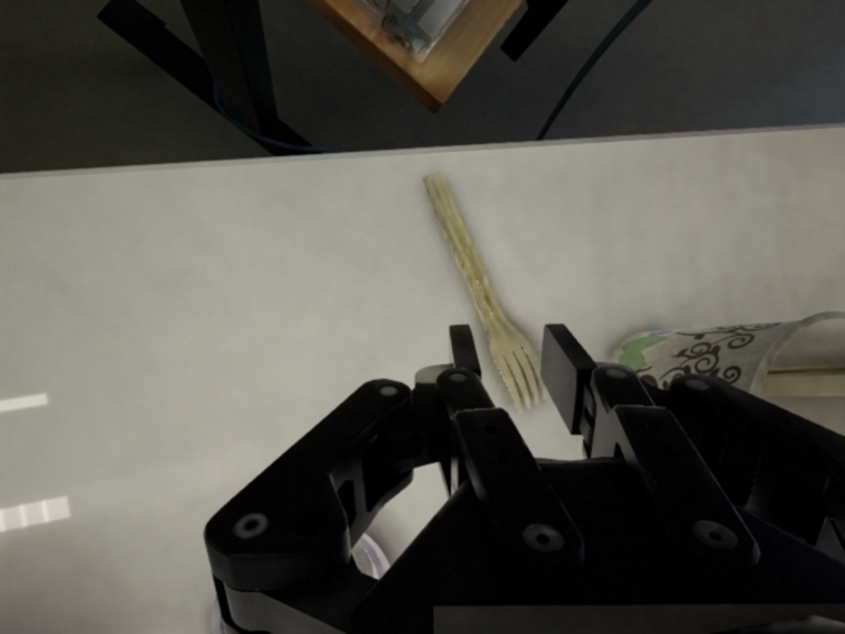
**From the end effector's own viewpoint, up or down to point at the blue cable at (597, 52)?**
Up.

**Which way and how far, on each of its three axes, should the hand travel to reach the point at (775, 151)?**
Right: 21.8 cm; up: 6.2 cm; forward: 19.1 cm.

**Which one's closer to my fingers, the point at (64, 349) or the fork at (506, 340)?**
The fork at (506, 340).

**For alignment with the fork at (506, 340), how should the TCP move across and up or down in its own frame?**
Right: 2.0 cm; down: 3.8 cm.

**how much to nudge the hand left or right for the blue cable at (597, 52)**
Right: 14.7 cm.

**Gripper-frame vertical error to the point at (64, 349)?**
Down: 2.4 cm.

